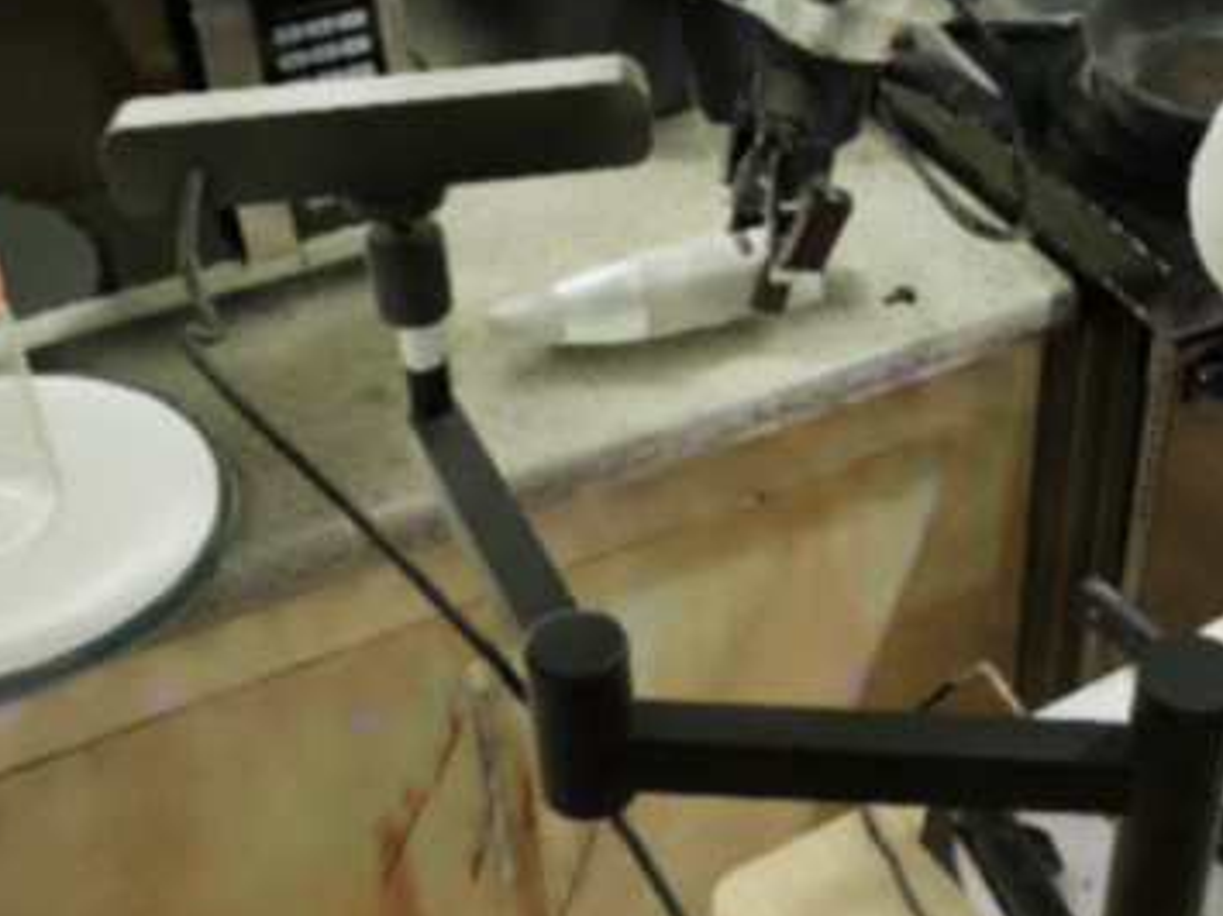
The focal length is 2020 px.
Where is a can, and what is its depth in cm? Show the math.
Location: (711, 280)
Endpoints: (486, 326), (760, 271)
Apparent span = √((760 - 486)² + (326 - 271)²) = 279 px
Actual span ≈ 17.2 cm
Distance = focal length × actual span / apparent span = 2020 × 17.2 / 279 = 124.5 cm
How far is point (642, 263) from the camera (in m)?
1.25
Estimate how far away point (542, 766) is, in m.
0.66
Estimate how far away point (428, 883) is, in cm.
139.2
